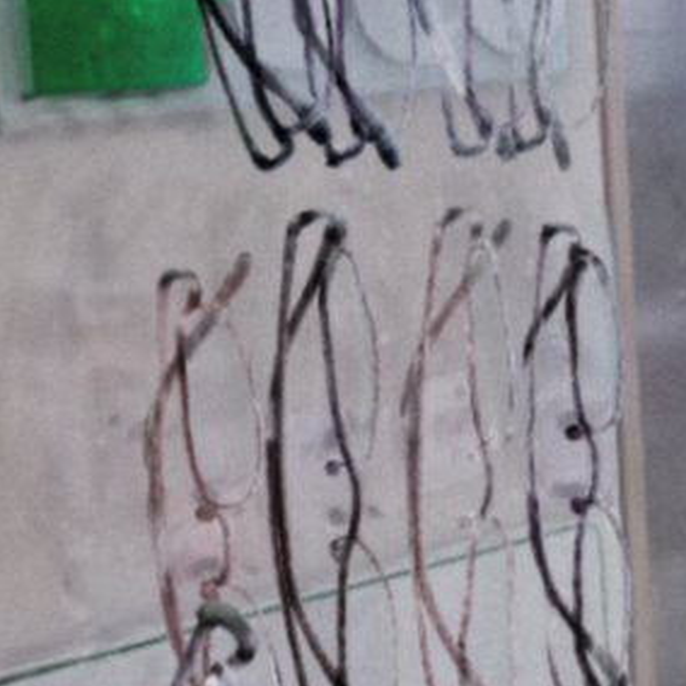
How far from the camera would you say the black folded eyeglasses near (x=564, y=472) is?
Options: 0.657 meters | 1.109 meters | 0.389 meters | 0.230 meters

0.389 meters

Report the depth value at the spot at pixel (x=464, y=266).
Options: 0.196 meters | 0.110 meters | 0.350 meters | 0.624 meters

0.350 meters

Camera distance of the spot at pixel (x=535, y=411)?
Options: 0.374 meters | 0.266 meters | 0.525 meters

0.374 meters

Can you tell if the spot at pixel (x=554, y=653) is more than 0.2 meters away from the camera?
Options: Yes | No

Yes

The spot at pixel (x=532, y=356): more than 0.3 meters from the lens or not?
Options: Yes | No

Yes

